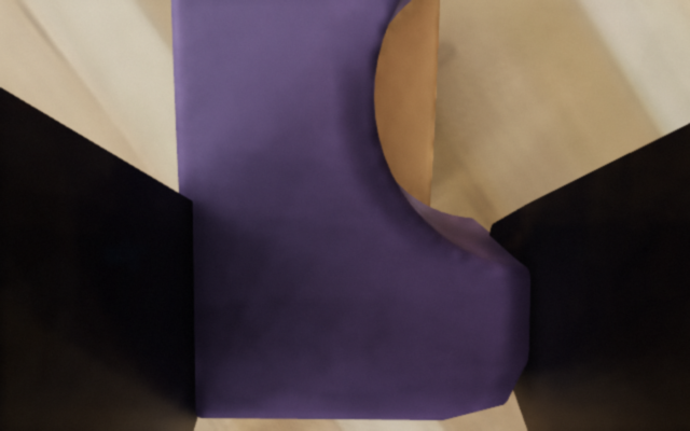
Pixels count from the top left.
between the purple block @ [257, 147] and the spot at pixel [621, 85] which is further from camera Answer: The spot at pixel [621, 85].
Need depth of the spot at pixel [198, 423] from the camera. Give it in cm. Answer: 20.5 centimeters.
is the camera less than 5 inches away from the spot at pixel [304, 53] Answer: Yes.
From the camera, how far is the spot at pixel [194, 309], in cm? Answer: 7.4 centimeters.
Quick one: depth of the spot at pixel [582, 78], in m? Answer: 0.189 meters.
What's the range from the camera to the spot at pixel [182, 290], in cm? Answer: 7.0 centimeters.
